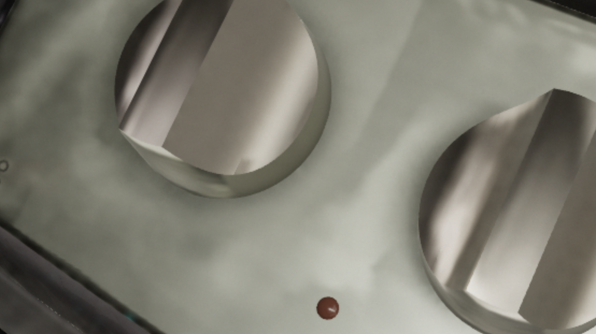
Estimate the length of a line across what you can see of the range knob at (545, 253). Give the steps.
True span ≈ 4.8 cm
Opposite edges: (480, 122), (585, 331)
Span in the image = √((585 − 480)² + (331 − 122)²) = 234 px
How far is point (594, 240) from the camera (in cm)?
21.7
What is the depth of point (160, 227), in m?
0.25
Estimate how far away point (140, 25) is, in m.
0.25
